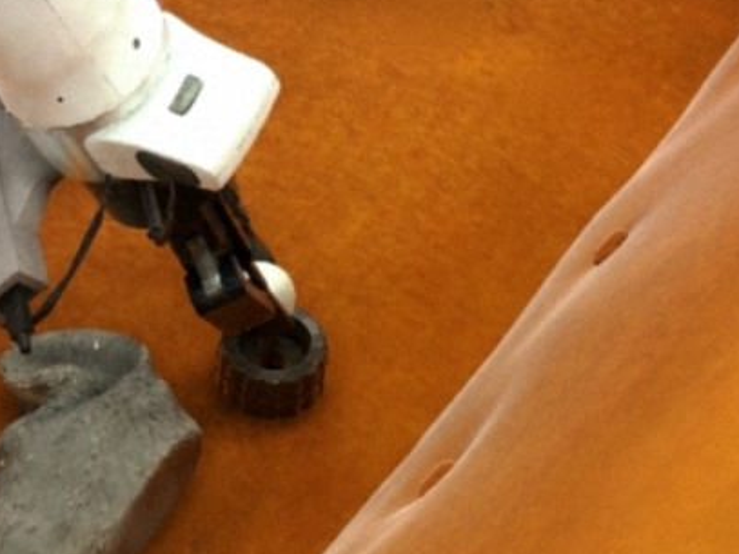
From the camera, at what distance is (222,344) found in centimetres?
166.4

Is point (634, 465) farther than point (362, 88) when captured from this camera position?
No

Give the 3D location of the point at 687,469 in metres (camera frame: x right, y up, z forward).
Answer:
(0.119, -0.072, 1.146)

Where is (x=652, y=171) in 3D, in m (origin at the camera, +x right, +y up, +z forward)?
(0.143, 0.053, 1.549)

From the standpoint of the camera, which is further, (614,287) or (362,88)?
(362,88)

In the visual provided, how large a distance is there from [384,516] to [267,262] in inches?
11.57

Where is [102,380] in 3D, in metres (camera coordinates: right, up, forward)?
(-0.138, -0.054, 1.596)

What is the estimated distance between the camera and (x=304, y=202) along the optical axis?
1773 mm

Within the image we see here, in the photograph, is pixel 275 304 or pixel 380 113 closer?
pixel 275 304

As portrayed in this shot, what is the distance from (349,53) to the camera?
6.070ft

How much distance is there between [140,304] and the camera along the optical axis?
1.716 m

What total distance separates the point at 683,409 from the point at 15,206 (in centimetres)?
43.4

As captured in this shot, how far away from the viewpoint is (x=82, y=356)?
5.353 feet

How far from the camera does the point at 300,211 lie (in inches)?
69.64

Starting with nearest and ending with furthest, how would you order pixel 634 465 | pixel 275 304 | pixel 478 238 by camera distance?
1. pixel 634 465
2. pixel 275 304
3. pixel 478 238

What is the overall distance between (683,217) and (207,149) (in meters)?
0.226

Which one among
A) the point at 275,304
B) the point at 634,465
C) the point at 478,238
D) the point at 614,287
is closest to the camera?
the point at 634,465

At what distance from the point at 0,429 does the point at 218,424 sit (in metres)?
0.117

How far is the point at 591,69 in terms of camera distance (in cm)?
185.8

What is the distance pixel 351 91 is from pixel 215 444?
0.274 metres

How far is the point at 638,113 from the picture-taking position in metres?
1.843

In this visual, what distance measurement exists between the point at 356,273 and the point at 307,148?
97mm

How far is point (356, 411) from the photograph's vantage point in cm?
168.3
